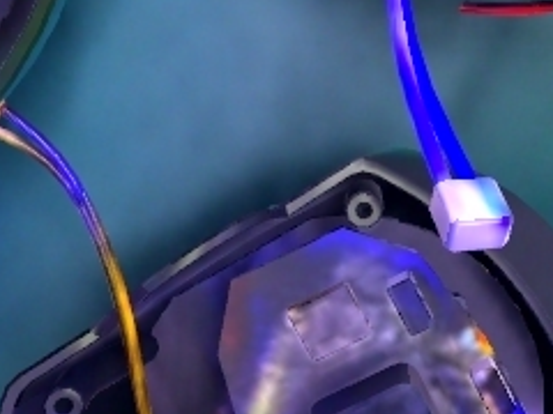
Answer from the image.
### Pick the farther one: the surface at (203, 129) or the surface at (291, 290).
the surface at (203, 129)

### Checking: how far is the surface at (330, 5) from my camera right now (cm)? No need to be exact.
about 17 cm

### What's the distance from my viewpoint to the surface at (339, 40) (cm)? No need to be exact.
about 17 cm

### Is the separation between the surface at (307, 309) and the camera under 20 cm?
yes

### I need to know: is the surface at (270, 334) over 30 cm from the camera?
no

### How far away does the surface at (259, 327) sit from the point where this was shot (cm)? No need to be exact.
about 15 cm

